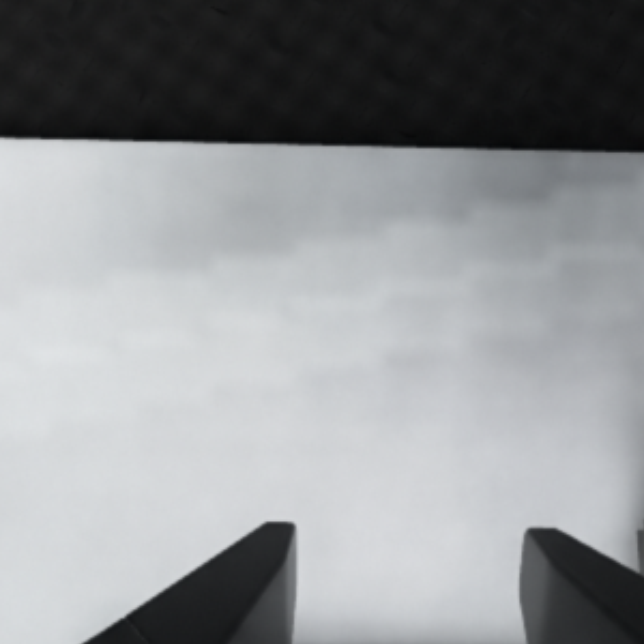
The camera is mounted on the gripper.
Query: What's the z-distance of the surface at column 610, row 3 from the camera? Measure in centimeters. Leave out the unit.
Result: 19
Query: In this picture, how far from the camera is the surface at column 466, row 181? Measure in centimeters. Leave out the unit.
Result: 17
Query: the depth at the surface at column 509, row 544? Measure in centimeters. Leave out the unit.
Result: 15
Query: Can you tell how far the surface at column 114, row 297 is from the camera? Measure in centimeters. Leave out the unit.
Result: 17
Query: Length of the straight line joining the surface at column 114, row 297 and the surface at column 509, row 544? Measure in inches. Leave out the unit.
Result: 4
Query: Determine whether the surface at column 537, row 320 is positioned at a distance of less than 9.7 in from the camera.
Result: Yep
